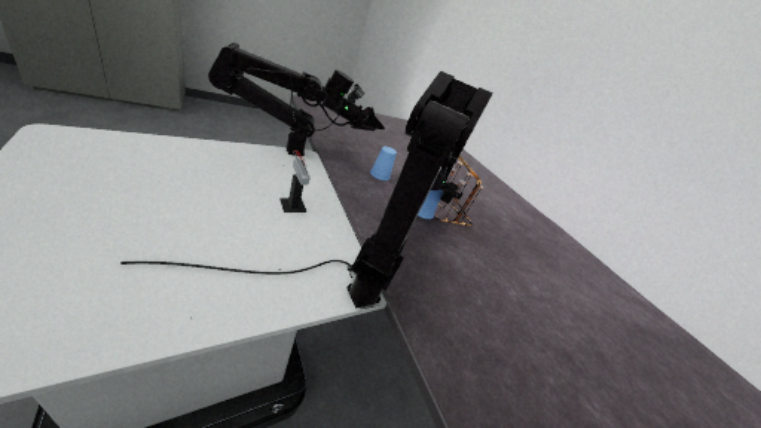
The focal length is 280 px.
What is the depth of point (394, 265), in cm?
52.7
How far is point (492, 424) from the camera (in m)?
0.459
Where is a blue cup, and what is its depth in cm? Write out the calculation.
Pixel: (388, 159)
Edges: (377, 179), (393, 148)
Size in the image = √((393 - 377)² + (179 - 148)²) = 35 px
Real size ≈ 12.3 cm
Distance = focal length × real size / size in the image = 280 × 12.3 / 35 = 98.4 cm
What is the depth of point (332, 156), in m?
1.040
